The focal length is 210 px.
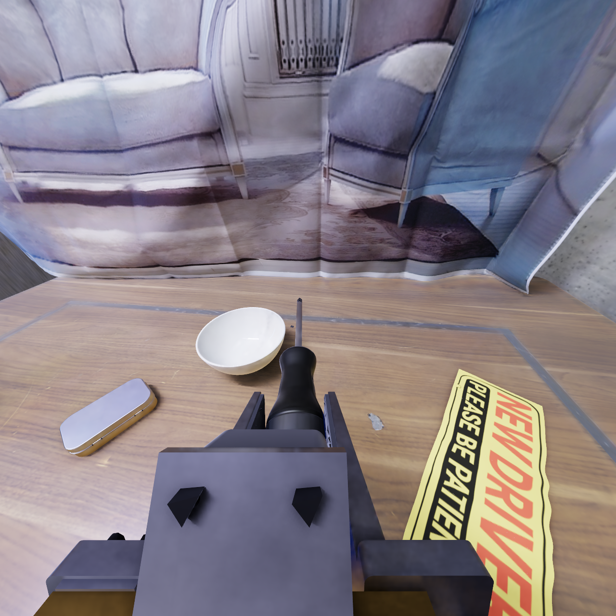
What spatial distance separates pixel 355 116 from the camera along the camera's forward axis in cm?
39.1

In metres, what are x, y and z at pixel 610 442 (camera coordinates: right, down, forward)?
(0.367, 0.164, 0.256)

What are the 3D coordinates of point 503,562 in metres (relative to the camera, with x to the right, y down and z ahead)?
(0.170, 0.221, 0.183)

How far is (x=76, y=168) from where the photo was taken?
20.01 inches

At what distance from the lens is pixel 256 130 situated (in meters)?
0.403

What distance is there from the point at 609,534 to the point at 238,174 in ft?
2.294

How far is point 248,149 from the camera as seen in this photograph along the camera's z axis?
42.0 cm

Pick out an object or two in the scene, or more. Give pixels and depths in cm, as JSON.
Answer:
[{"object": "white bowl", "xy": [221, 344], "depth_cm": 37.9}, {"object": "screwdriver", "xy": [305, 416], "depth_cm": 10.7}, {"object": "flat grey box", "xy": [137, 394], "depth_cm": 30.4}]

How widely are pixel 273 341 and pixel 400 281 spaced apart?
0.408m

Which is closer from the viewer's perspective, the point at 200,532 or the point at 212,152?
the point at 200,532

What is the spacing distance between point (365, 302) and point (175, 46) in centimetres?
61.1

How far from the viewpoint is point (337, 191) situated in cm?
47.4

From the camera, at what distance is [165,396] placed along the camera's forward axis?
1.069 feet

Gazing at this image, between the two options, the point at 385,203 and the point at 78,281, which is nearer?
the point at 385,203

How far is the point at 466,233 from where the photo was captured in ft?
1.694

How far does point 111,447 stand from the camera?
27.0cm

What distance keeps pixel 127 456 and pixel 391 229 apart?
626 mm

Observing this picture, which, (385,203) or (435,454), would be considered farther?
(385,203)
